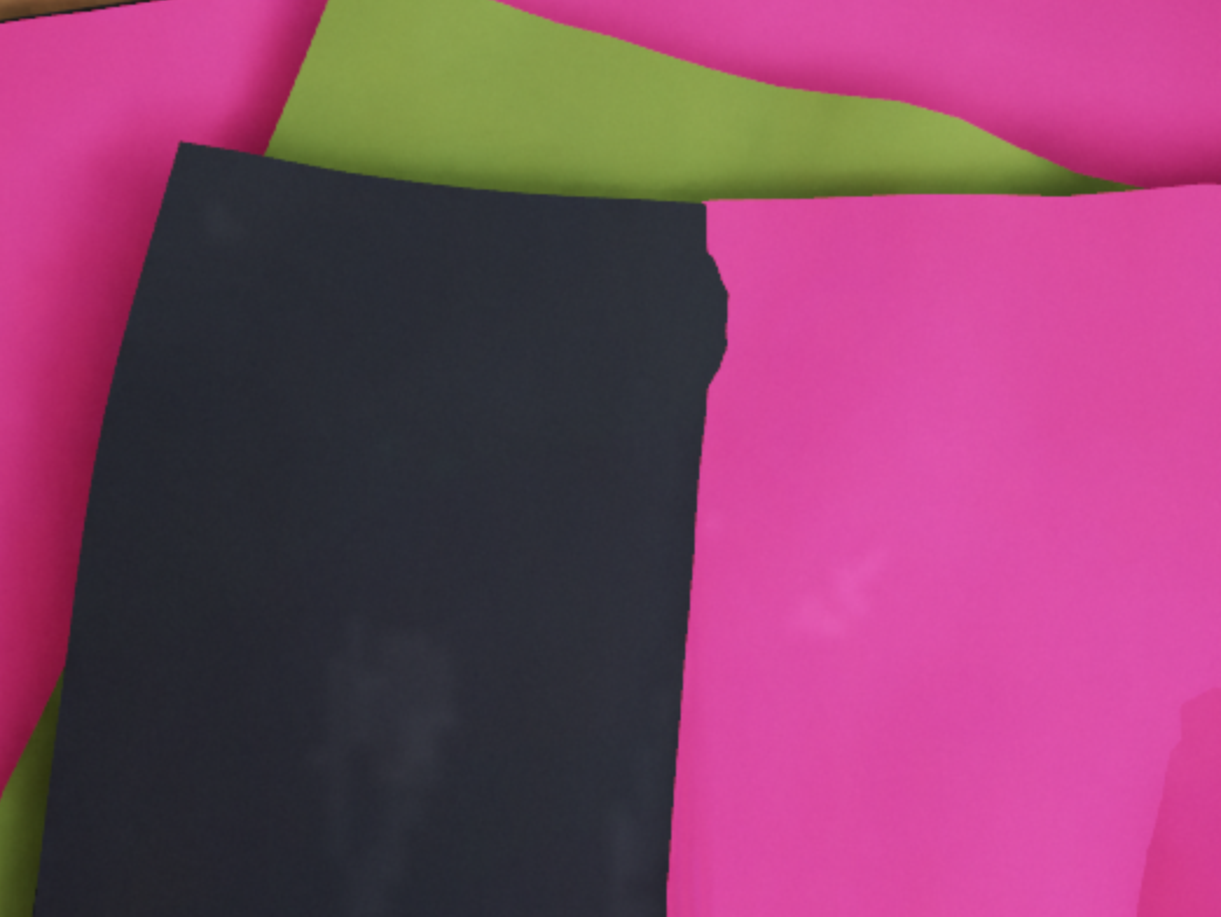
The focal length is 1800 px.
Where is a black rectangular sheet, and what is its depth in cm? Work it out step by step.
Pixel: (410, 391)
Endpoints: (61, 693), (678, 731)
Span in pixels = √((678 − 61)² + (731 − 693)²) = 618 px
True span ≈ 6.3 cm
Depth = focal length × true span ÷ span in pixels = 1800 × 6.3 ÷ 618 = 18.3 cm
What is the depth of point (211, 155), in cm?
19.7
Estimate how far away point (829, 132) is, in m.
0.199
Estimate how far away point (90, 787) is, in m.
0.184
